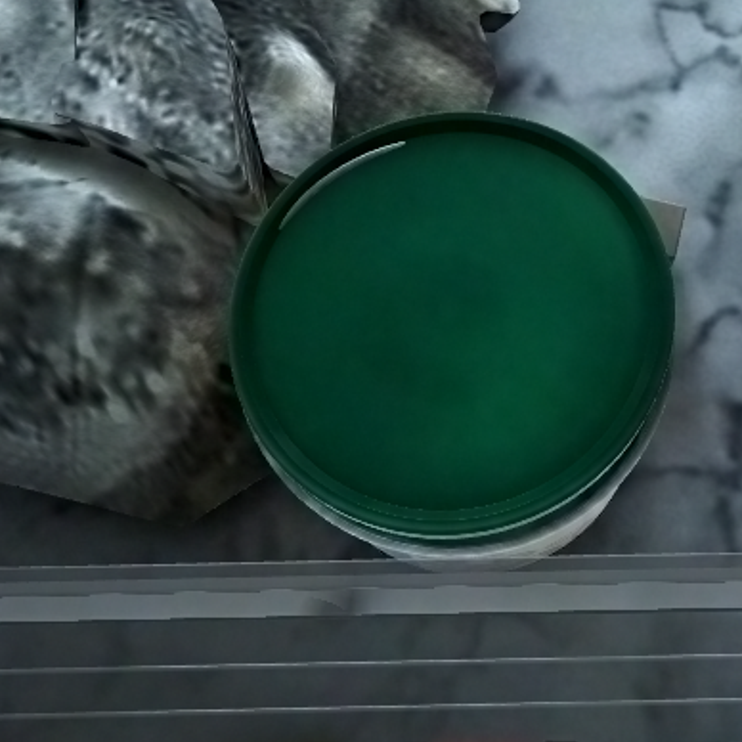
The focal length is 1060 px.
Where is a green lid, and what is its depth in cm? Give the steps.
Position in the image: (433, 297)
Edges: (228, 325), (675, 325)
Apparent size = 675 - 228 = 447 px
True size ≈ 8.5 cm
Depth = focal length * true size / apparent size = 1060 * 8.5 / 447 = 20.2 cm
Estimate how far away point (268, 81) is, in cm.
23.6
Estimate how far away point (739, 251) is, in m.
0.28
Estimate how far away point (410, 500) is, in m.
0.19
